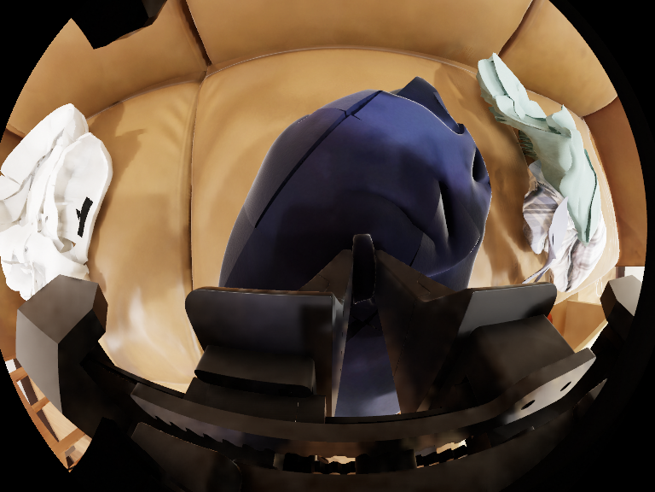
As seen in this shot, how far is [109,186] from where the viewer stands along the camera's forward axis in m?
0.241

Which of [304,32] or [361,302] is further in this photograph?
[304,32]

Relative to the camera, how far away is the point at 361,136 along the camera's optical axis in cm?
14.6

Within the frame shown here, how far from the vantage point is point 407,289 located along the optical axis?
0.065 metres

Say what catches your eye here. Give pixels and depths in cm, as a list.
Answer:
- plaid garment [553,227]: 19.4 cm
- teal cloth [562,142]: 15.1 cm

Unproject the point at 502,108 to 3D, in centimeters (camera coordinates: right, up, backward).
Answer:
(24.1, 19.0, -22.3)

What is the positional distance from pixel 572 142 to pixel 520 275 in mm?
211

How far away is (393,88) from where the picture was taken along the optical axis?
28.9cm

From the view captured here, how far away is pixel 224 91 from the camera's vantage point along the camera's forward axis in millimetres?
289

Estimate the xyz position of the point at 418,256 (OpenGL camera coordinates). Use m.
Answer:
(0.049, -0.006, -0.122)

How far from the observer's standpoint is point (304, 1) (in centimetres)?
20.8

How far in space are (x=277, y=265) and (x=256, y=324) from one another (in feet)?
0.316

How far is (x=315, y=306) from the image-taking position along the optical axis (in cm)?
3.7

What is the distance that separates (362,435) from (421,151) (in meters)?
0.160

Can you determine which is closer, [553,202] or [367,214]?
[367,214]

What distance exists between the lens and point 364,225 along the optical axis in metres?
0.115

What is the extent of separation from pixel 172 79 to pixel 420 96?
1.361ft

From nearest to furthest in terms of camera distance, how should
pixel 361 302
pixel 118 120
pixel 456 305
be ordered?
pixel 456 305
pixel 361 302
pixel 118 120
